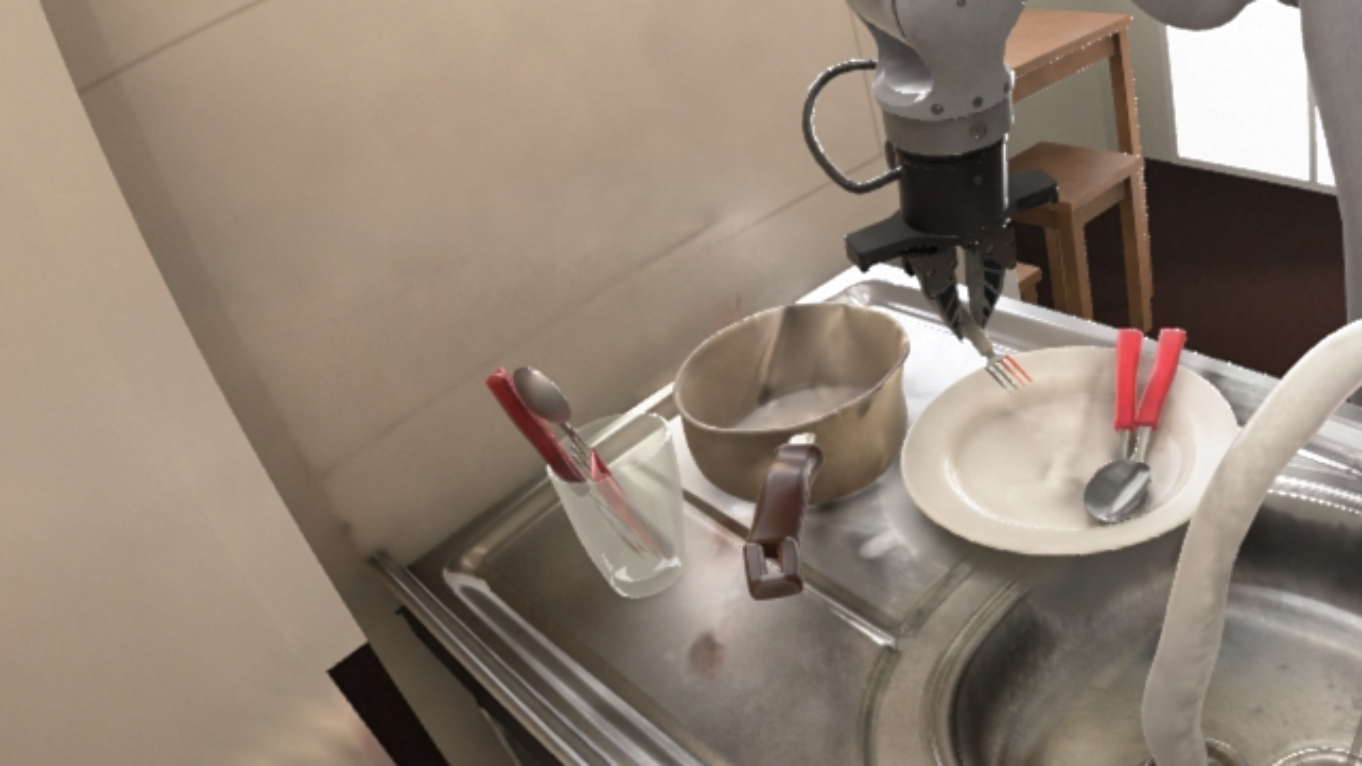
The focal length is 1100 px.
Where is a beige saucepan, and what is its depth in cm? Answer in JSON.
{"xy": [788, 370], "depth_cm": 89.4}
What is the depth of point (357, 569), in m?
0.786
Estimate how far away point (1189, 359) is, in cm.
81.0
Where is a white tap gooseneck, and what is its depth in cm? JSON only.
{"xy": [1307, 389], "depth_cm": 31.6}
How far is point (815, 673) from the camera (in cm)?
65.9
